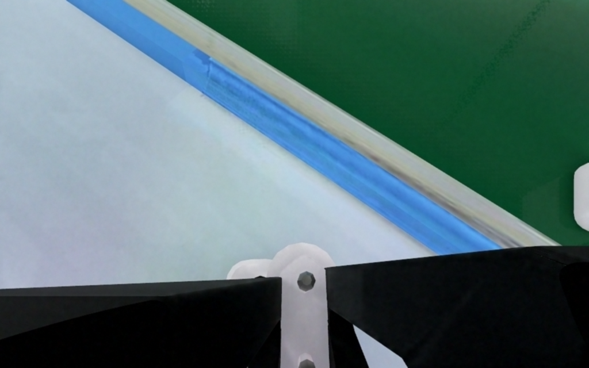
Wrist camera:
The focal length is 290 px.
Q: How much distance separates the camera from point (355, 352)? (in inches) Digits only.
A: 2.6
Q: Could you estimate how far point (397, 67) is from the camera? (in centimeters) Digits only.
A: 23.6
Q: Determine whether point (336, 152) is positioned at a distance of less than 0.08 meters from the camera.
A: No.
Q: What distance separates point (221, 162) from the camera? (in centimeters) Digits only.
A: 18.2
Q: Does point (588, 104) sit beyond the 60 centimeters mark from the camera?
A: No.
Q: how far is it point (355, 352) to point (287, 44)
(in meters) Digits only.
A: 0.237
